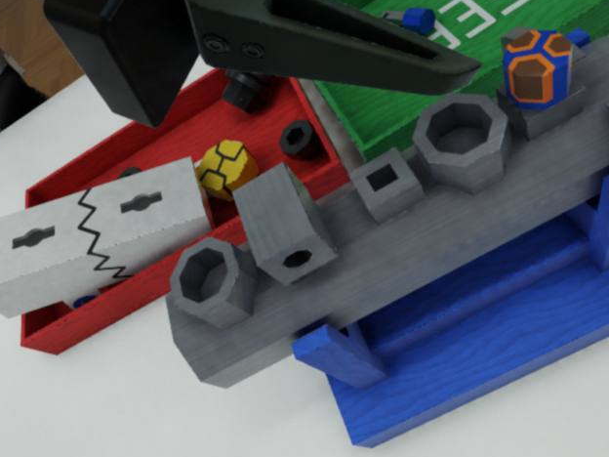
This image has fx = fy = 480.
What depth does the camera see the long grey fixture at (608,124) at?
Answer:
148 mm
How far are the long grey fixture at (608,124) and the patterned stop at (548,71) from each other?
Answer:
36 mm
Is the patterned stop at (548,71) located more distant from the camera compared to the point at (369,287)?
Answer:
nope
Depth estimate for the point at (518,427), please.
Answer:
229 mm
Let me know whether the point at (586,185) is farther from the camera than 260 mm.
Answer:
nope
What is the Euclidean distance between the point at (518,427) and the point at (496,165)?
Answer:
141 mm
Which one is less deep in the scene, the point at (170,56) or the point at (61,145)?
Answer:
the point at (170,56)
